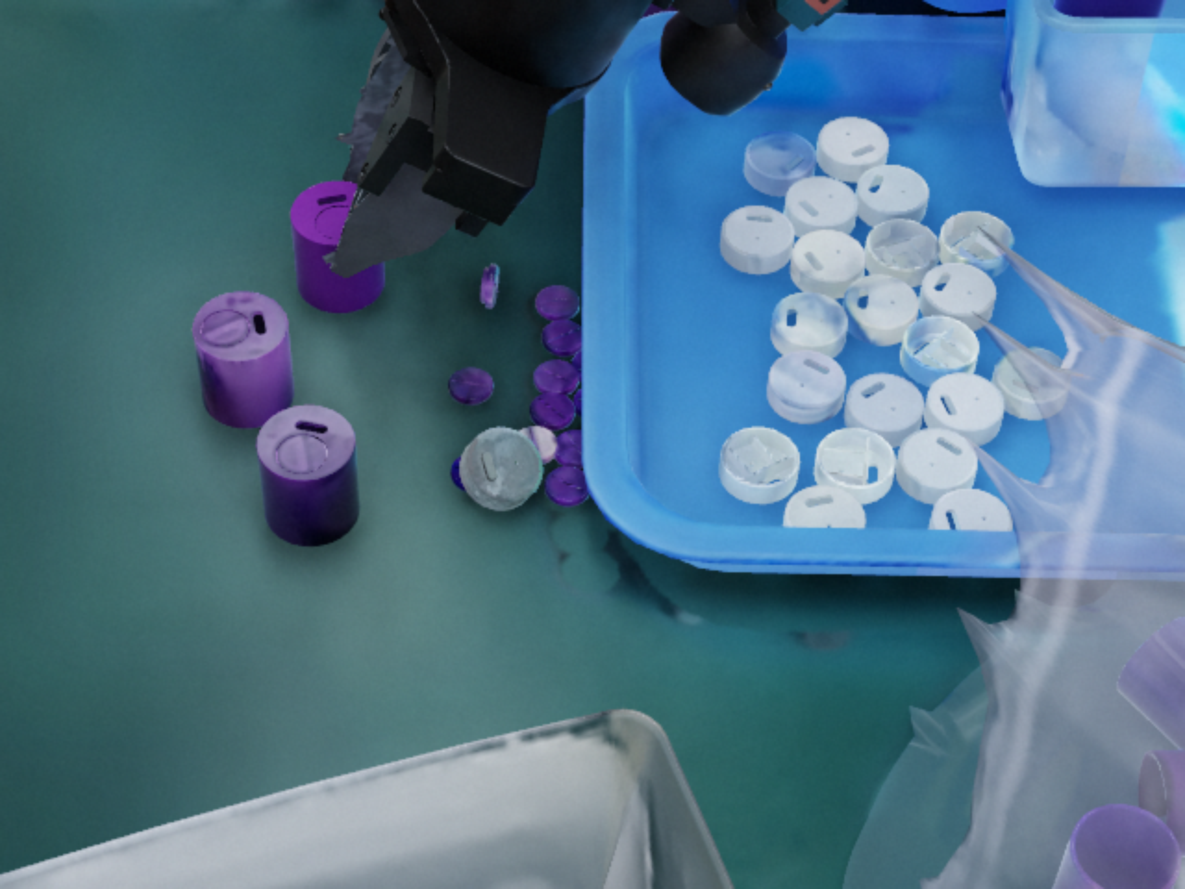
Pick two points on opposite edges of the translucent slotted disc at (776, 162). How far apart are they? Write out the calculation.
Real size ≈ 2.3 cm
Opposite edges: (744, 162), (816, 162)
Size in pixels = 816 − 744 = 72 px
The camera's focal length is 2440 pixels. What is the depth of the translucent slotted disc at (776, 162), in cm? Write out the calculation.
Depth = focal length × real size ÷ size in pixels = 2440 × 2.3 ÷ 72 = 77.9 cm
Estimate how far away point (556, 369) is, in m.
0.728
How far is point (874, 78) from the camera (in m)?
0.800
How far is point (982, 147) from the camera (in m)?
0.798
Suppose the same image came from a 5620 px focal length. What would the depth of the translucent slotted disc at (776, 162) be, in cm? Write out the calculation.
Depth = focal length × real size ÷ size in pixels = 5620 × 2.3 ÷ 72 = 179.5 cm
